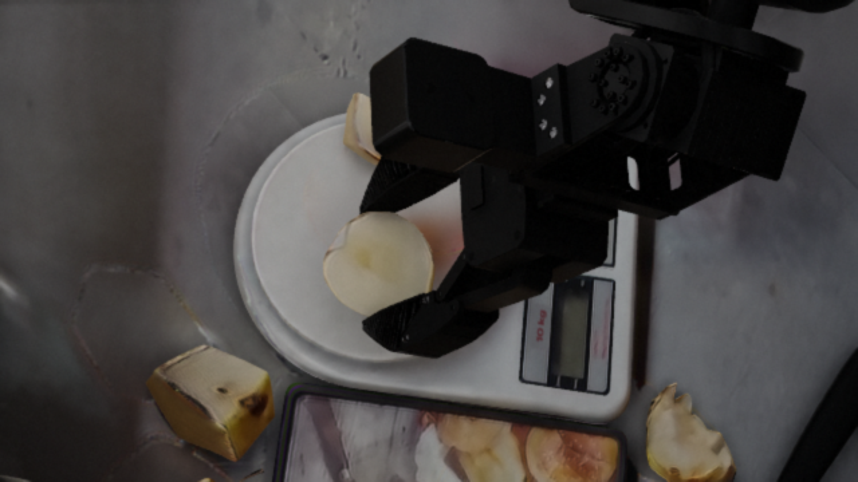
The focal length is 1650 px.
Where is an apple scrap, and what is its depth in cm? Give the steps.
Position in the image: (683, 447)
Opposite edges: (654, 470), (706, 428)
Span in the image = √((706 - 654)² + (470 - 428)²) = 67 px
True span ≈ 4.2 cm
Depth = focal length × true span / span in the image = 1650 × 4.2 / 67 = 103.4 cm
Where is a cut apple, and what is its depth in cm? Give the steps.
Position in the image: (369, 276)
Opposite edges: (325, 281), (426, 240)
Span in the image = √((426 - 325)² + (281 - 240)²) = 109 px
True span ≈ 6.0 cm
Depth = focal length × true span / span in the image = 1650 × 6.0 / 109 = 90.8 cm
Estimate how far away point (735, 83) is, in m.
0.71
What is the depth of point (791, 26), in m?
1.10
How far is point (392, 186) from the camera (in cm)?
89.4
